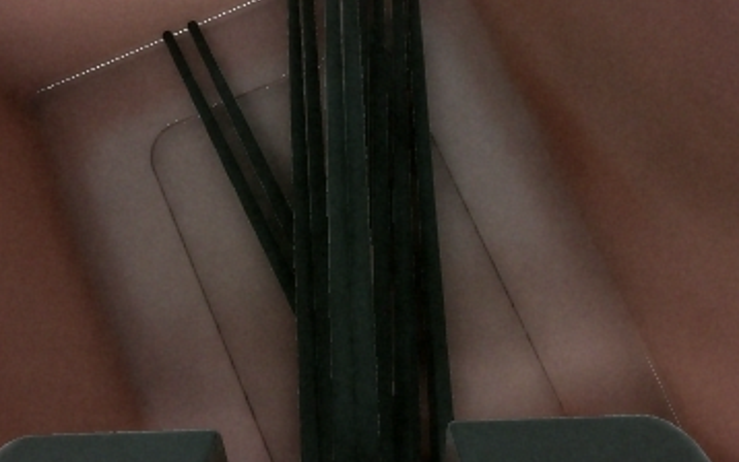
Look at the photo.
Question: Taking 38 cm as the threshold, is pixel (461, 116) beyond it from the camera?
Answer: No.

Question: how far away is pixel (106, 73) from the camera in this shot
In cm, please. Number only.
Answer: 21.3

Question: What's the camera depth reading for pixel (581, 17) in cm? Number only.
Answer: 17.4

